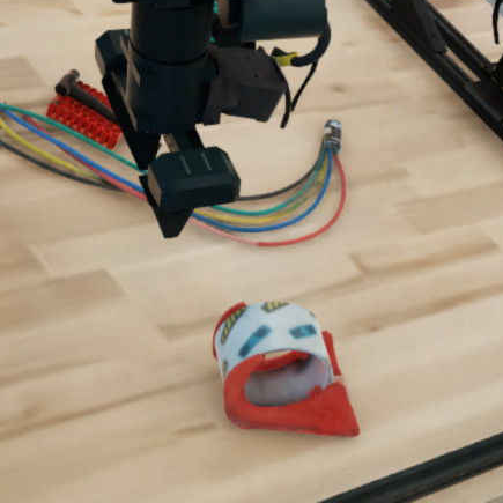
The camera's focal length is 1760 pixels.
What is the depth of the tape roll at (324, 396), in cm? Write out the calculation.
Real span ≈ 10.4 cm
Edges: (285, 301), (285, 431)
Span in pixels = 431 − 301 = 130 px
Distance from the camera = focal length × real span / span in pixels = 1760 × 10.4 / 130 = 140.8 cm
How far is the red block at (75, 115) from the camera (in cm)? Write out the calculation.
Real span ≈ 6.8 cm
Edges: (50, 102), (118, 138)
Span in pixels = √((118 − 50)² + (138 − 102)²) = 77 px
Distance from the camera = focal length × real span / span in pixels = 1760 × 6.8 / 77 = 155.4 cm
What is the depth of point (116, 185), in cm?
151.2
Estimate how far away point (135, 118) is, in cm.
125.4
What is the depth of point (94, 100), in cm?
157.1
